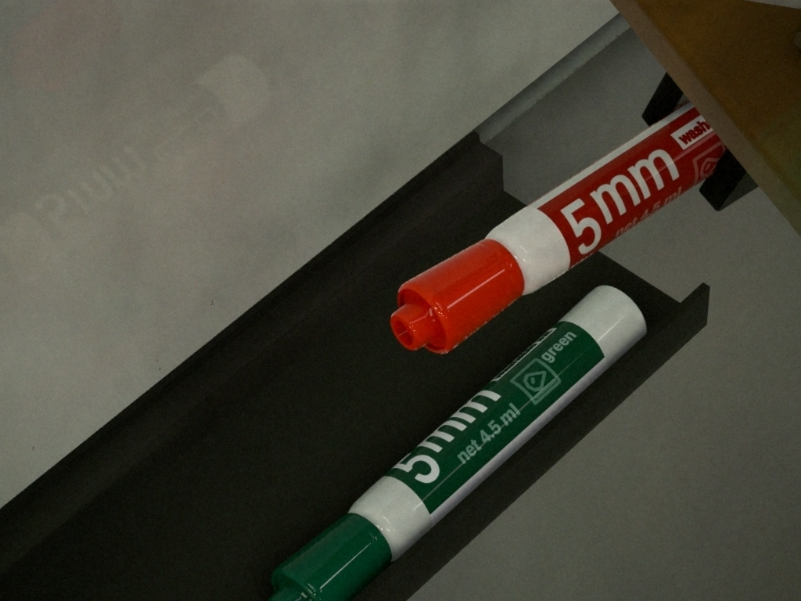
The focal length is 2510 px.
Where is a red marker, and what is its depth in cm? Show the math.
Position in the image: (595, 217)
Edge pixels: (588, 166), (629, 229)
Size in the image = √((629 − 588)² + (229 − 166)²) = 75 px
Physical size ≈ 1.7 cm
Distance from the camera = focal length × physical size / size in the image = 2510 × 1.7 / 75 = 56.9 cm
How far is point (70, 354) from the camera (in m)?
0.577
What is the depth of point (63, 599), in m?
0.593
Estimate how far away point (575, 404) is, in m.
0.613
